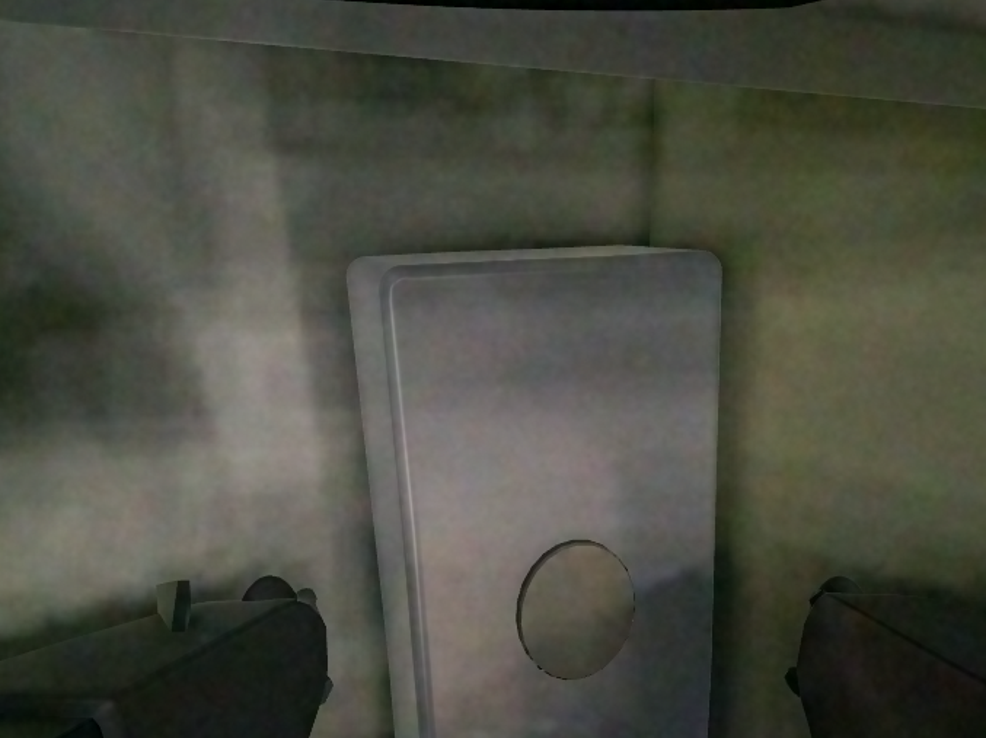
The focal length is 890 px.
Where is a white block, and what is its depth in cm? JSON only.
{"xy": [596, 665], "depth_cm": 10.0}
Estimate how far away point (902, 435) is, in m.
0.077
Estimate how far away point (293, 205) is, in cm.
9.9
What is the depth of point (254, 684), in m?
0.069
